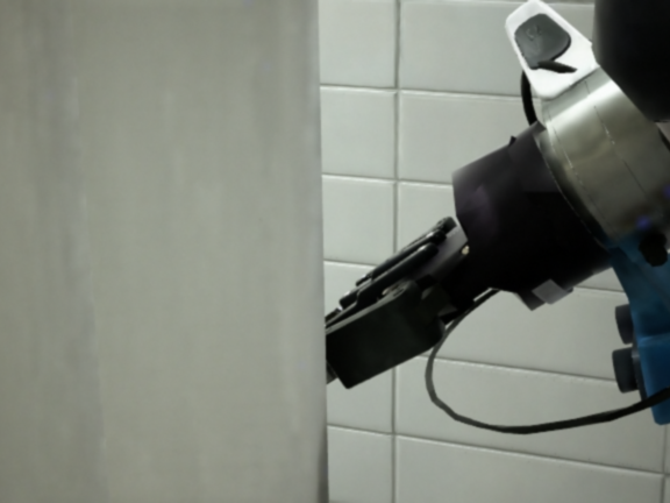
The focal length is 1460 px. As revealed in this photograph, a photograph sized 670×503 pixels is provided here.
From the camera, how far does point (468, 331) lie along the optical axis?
47.21 inches

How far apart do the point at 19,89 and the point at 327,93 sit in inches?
29.73

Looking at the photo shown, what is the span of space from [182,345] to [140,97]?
0.348 feet

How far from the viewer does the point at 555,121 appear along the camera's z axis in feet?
2.050

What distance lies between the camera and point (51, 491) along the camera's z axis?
478 millimetres

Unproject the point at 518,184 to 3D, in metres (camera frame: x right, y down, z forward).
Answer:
(0.080, -0.029, 0.635)

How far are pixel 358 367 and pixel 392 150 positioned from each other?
1.809 feet

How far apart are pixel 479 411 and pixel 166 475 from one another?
2.031ft

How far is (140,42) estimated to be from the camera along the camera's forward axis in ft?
1.903

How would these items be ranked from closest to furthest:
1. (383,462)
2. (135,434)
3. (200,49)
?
(200,49) → (135,434) → (383,462)

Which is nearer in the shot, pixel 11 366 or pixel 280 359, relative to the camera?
pixel 11 366

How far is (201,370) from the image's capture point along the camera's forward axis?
0.619 meters

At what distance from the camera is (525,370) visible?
1192 mm

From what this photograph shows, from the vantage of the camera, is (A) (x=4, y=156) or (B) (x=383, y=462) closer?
(A) (x=4, y=156)

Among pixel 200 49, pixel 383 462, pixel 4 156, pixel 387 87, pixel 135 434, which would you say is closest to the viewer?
pixel 4 156

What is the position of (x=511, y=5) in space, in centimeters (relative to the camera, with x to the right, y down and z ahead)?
(13.4, -18.7, 111.3)

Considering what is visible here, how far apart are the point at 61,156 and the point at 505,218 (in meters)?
0.242

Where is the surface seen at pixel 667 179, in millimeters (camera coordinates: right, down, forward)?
(137, -30, 605)

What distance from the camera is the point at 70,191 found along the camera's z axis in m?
0.457

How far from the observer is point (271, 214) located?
23.67 inches

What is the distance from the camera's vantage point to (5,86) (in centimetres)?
43.8

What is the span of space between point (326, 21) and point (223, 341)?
59.8 centimetres

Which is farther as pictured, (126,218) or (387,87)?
(387,87)
